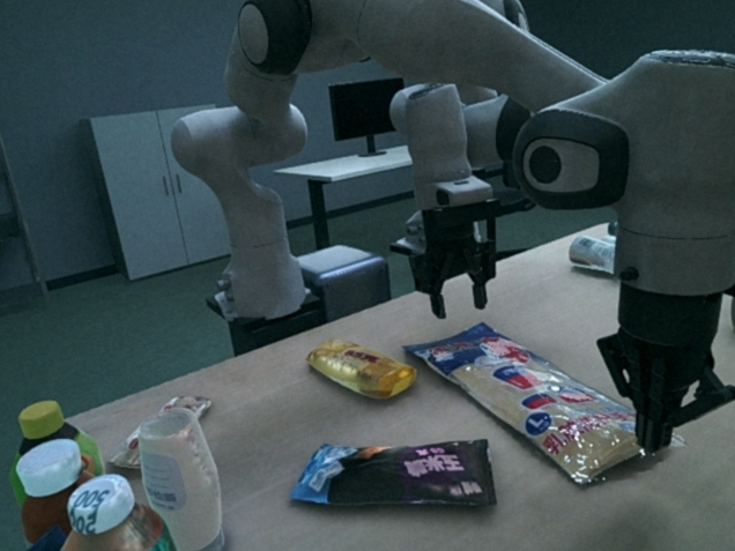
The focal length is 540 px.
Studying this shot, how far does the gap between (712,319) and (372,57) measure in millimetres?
412

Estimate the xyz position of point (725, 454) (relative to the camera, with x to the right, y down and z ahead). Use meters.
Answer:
(0.368, 0.185, 0.582)

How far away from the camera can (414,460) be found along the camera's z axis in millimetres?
568

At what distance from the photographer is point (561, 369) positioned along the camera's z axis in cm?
77.4

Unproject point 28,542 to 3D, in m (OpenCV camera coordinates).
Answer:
(-0.244, 0.192, 0.379)

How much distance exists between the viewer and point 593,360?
30.98 inches

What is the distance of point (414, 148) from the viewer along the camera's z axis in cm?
79.6

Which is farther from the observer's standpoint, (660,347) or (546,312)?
(546,312)

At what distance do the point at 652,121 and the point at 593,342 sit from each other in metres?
0.498

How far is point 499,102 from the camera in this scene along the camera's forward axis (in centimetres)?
80.5

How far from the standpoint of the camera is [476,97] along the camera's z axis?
1.202 meters

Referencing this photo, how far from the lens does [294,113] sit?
96.6cm

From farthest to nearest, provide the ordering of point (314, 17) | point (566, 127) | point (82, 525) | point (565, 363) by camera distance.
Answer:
1. point (565, 363)
2. point (314, 17)
3. point (566, 127)
4. point (82, 525)

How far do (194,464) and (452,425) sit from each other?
1.074ft

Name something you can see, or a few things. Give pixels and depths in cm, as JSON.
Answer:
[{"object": "white bottle", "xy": [172, 455], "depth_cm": 45.0}, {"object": "long flat packet", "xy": [529, 408], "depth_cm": 63.4}, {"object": "gold snack pack", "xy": [359, 367], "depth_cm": 75.5}, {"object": "dark purple snack pack", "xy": [452, 467], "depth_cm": 55.8}]

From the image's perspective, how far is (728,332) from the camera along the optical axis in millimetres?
832

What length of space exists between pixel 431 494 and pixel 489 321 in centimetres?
45.5

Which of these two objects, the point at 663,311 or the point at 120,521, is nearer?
the point at 120,521
